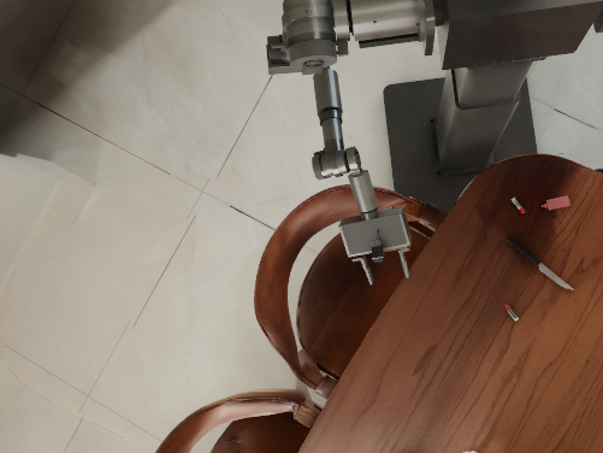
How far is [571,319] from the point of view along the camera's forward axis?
1.871 m

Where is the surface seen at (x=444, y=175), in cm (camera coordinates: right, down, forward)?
(48.1, -17.2, 265.5)

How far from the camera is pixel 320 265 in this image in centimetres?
223.4

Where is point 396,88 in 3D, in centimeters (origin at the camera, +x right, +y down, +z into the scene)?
(32.7, -47.4, 271.7)

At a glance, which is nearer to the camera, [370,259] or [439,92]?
[370,259]

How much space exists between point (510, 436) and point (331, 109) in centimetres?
87.2

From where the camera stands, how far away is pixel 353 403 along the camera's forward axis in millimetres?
1904

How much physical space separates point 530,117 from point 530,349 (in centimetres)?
104.1

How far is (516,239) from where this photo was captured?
191.3 cm

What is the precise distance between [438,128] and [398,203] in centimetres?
60.5

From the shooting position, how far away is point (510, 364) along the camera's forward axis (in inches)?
73.75

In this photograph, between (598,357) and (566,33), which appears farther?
(598,357)

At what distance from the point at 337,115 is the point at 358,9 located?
1.231 ft

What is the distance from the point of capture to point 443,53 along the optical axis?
1.576m

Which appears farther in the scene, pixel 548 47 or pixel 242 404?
pixel 242 404

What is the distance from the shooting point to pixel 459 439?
186.3cm

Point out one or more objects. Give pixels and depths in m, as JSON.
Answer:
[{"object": "black handled knife", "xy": [518, 247], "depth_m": 1.901}]

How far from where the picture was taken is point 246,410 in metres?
1.922
